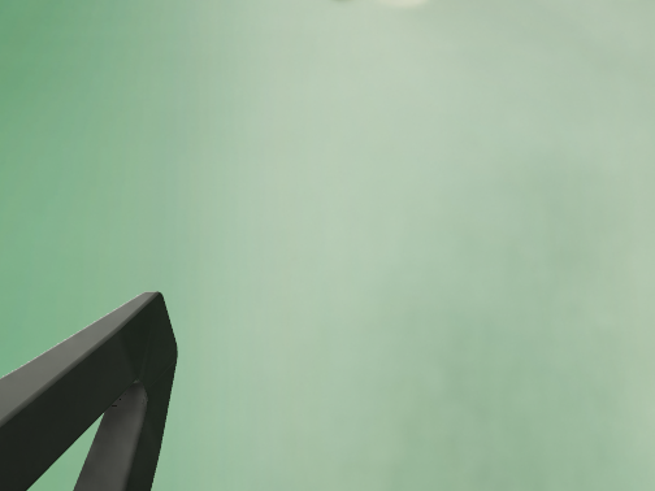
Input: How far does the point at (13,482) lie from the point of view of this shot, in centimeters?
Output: 8.0 centimeters
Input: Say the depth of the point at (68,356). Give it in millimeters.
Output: 93 millimeters
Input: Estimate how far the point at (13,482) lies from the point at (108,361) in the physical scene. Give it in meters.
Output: 0.022 meters
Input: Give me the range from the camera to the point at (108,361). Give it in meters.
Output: 0.100 meters
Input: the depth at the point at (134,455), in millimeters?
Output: 108 millimeters
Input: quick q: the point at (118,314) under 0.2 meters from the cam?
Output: yes
